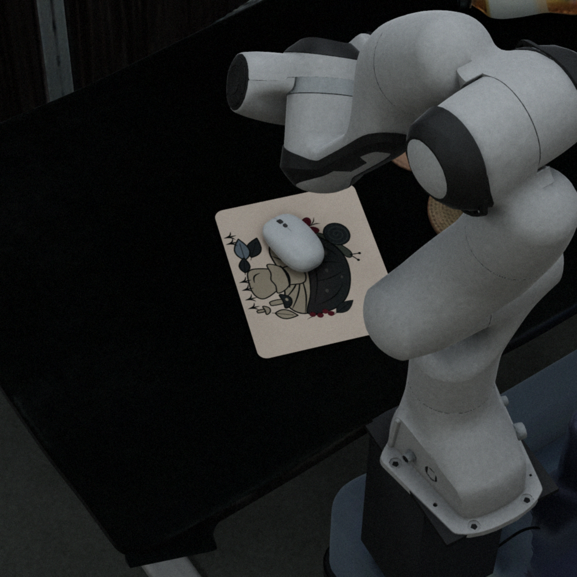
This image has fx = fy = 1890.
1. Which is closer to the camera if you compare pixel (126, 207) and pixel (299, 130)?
pixel (299, 130)
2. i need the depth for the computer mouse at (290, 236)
2.6 m
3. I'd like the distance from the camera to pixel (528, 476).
2.4 m
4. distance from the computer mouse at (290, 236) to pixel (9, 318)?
0.4 m
